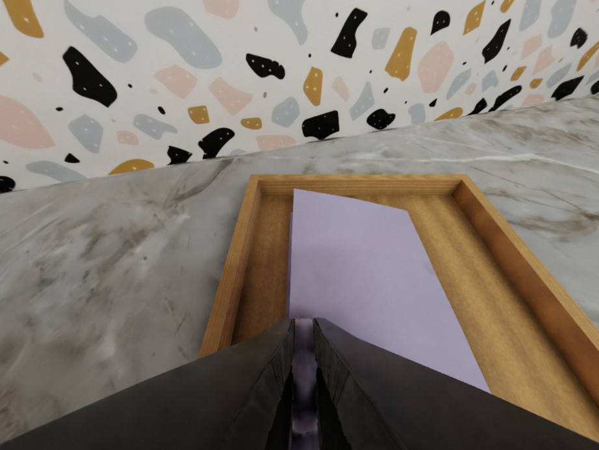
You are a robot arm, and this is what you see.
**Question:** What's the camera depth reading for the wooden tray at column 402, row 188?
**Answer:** ~180 mm

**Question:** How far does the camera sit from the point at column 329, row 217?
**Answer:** ~140 mm

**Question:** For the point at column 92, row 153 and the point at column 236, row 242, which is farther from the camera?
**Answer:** the point at column 92, row 153

